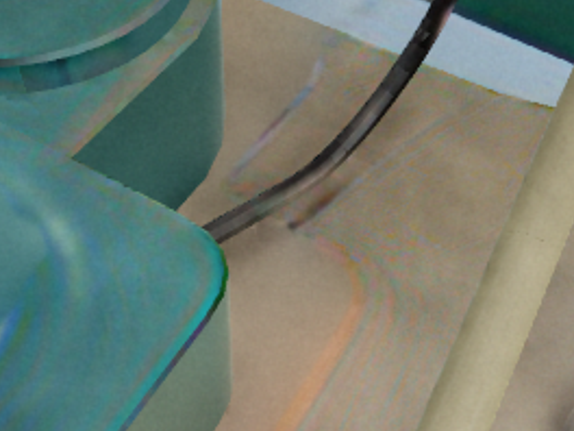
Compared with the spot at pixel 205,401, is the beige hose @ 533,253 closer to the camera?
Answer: Yes.
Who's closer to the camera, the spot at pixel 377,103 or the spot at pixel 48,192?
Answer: The spot at pixel 48,192.
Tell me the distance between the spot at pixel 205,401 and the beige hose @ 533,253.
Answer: 3.9 inches.
